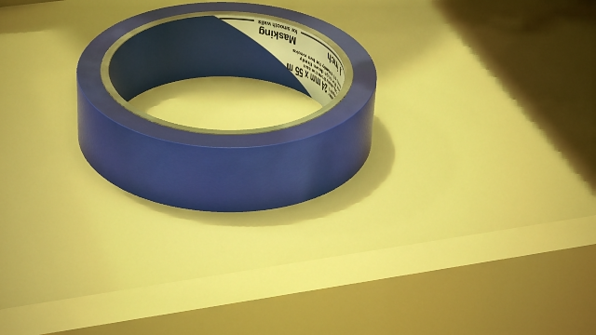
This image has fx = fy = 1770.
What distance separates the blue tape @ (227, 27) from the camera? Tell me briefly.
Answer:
606 mm from the camera.
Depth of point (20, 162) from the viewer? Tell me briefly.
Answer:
About 563 mm from the camera.
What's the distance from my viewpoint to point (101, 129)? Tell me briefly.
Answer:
I'd say 549 mm.
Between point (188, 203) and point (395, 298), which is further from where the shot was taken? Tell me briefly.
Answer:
The more distant is point (188, 203).
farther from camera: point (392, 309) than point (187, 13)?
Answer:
nope
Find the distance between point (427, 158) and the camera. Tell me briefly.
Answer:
Estimated at 575 mm.
